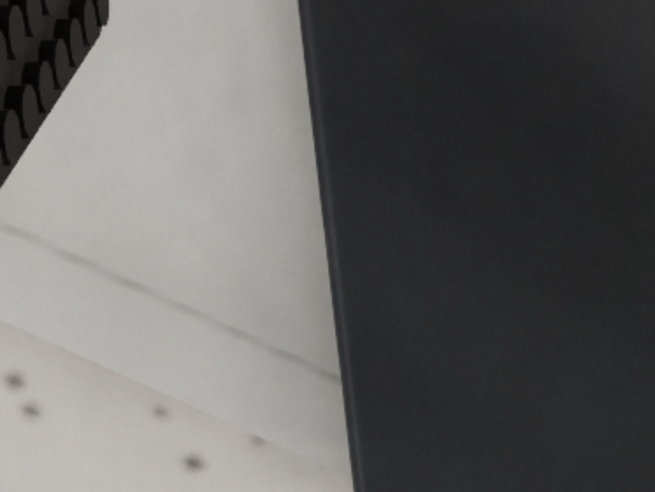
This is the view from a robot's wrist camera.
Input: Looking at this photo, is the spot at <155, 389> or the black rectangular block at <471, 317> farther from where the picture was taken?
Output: The spot at <155, 389>.
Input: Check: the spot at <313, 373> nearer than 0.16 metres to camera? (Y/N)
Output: N.
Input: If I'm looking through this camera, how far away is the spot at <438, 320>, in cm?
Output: 16.4 centimetres.
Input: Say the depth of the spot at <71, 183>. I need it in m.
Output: 0.192 metres.
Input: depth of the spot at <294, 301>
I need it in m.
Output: 0.195 metres.
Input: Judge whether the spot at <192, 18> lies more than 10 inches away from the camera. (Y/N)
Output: N.
